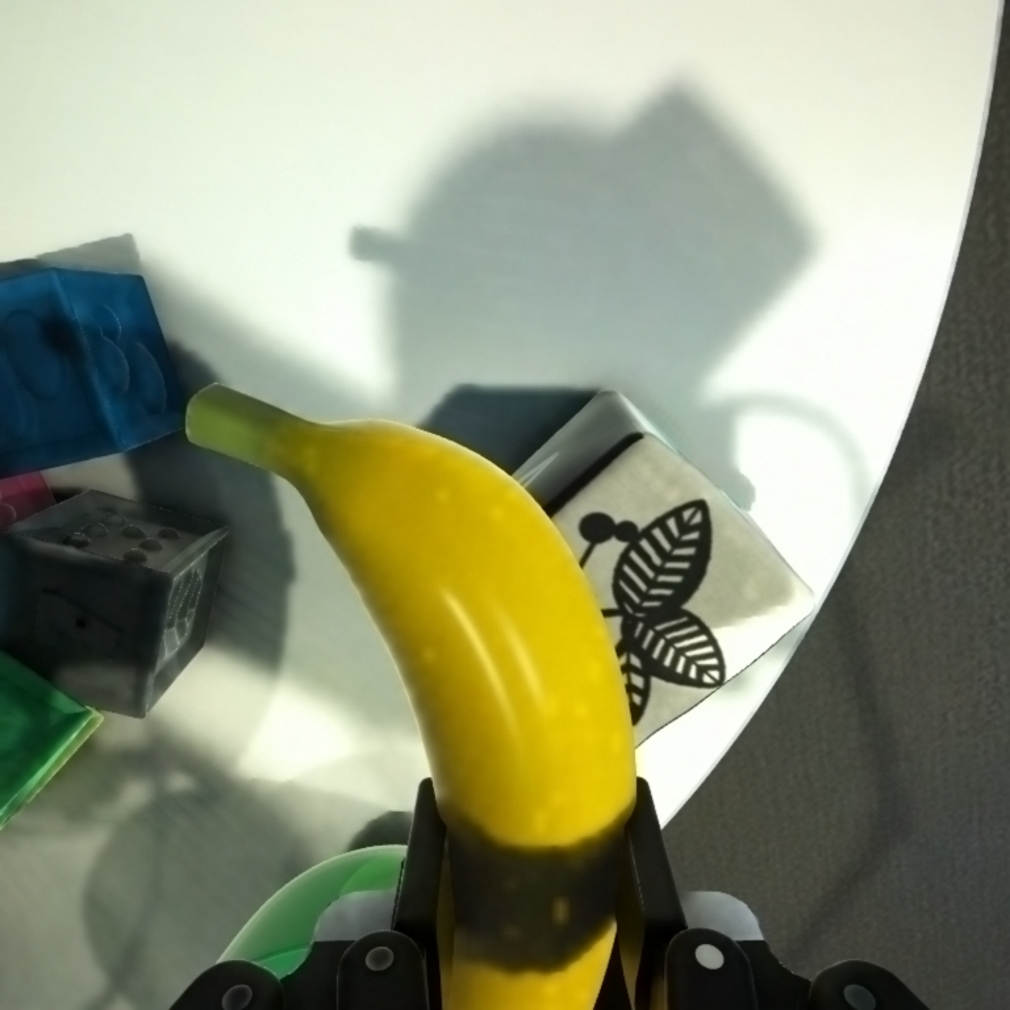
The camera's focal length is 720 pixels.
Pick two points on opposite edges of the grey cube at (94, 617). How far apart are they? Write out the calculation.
True size ≈ 7.5 cm
Edge pixels: (74, 699), (124, 498)
Size in pixels = sqrt((124 - 74)^2 + (699 - 498)^2) = 207 px
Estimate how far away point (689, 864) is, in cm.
122.4
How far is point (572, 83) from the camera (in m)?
0.237
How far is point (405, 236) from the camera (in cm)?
25.0
